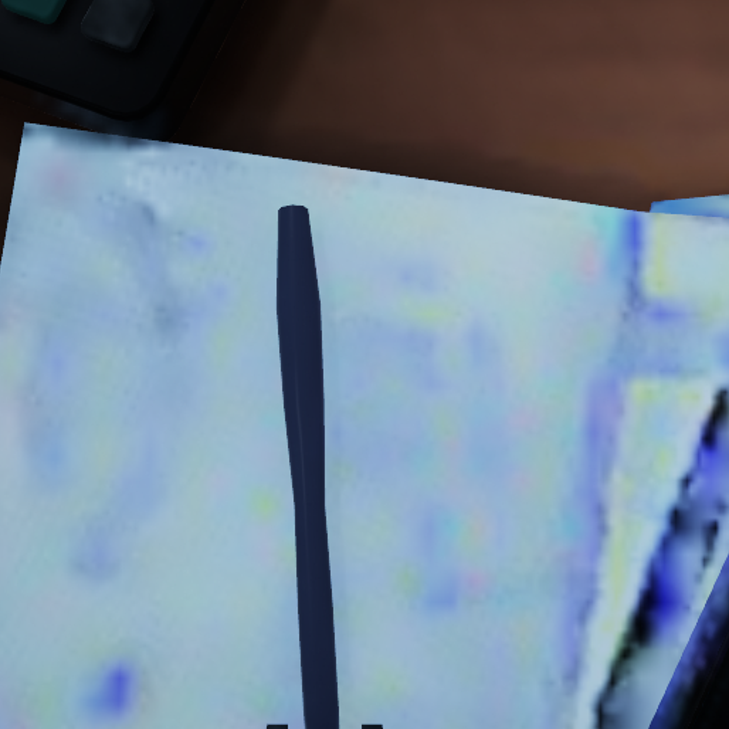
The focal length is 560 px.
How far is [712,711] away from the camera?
105 millimetres

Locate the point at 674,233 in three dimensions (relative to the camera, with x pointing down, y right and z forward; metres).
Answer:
(-0.027, 0.063, 0.118)

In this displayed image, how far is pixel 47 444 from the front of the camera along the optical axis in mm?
109

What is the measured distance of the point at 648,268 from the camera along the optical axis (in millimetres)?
118

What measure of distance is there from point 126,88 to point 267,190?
33 mm

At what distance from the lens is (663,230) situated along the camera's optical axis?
118mm

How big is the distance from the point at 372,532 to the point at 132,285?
7.0 centimetres

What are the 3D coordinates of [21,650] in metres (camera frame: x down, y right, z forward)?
(0.057, -0.068, 0.107)

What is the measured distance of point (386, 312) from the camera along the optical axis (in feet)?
0.374

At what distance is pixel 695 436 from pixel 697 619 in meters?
0.036

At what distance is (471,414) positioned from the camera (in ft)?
0.374

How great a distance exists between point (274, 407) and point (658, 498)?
8.0 centimetres

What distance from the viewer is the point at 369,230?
0.376 feet

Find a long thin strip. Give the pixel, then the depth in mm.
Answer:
(308, 535), 104 mm

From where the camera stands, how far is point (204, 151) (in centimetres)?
11.3
